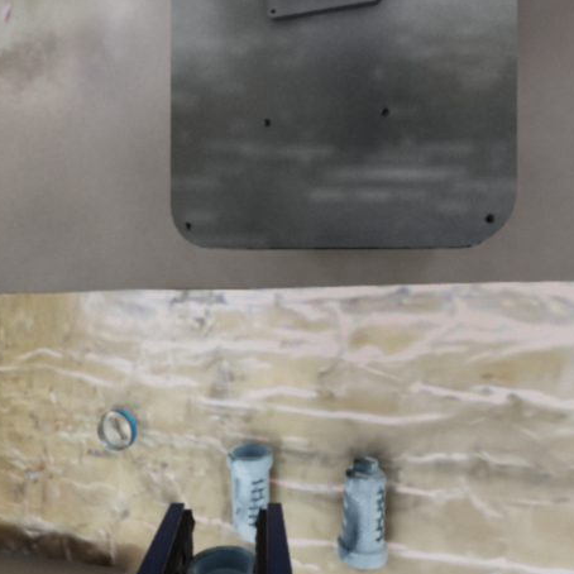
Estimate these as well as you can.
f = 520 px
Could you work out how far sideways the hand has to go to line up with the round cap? Left: 5.8 cm.
